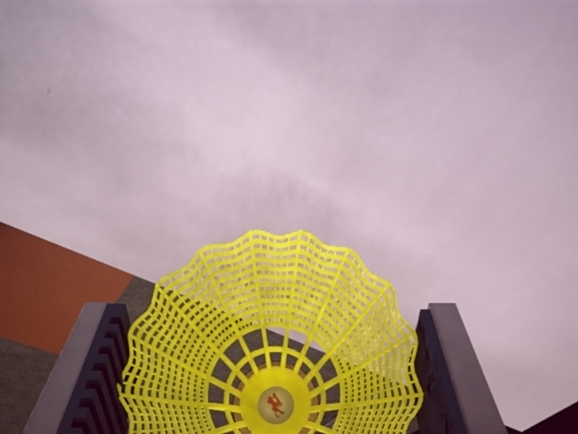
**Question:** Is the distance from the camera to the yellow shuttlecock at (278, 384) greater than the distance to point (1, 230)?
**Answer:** No.

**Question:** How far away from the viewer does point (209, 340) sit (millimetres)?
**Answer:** 144 mm.

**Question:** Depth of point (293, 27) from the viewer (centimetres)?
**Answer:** 20.1 cm.

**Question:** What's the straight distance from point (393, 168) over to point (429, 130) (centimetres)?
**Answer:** 2.4 cm.

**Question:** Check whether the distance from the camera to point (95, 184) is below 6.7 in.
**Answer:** No.

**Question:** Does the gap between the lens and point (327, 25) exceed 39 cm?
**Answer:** No.

